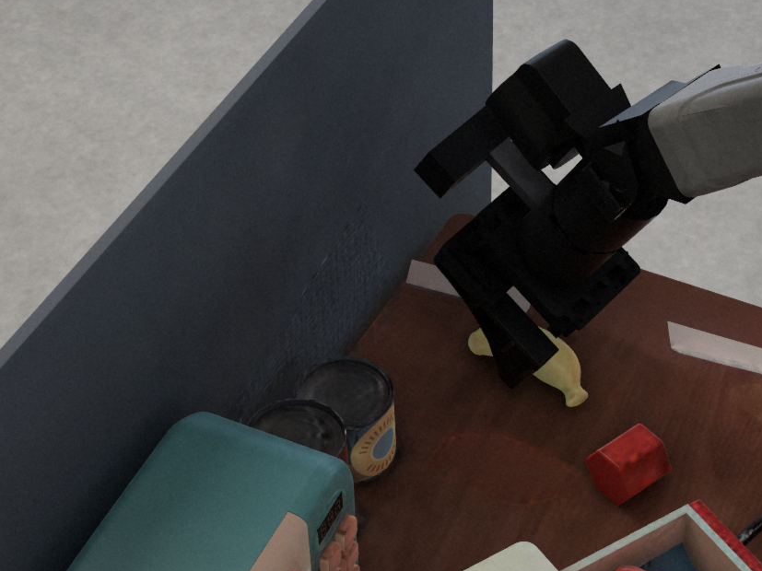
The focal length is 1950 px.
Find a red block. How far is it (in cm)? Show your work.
Pixel: (635, 458)
Endpoints: (595, 486), (662, 441)
Apparent size = sqrt((662 - 595)^2 + (486 - 441)^2) = 81 px
True size: about 5.4 cm
Depth = focal length * true size / apparent size = 1950 * 5.4 / 81 = 130.0 cm
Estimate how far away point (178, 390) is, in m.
1.154
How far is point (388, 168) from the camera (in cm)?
134.9
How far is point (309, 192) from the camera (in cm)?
123.9
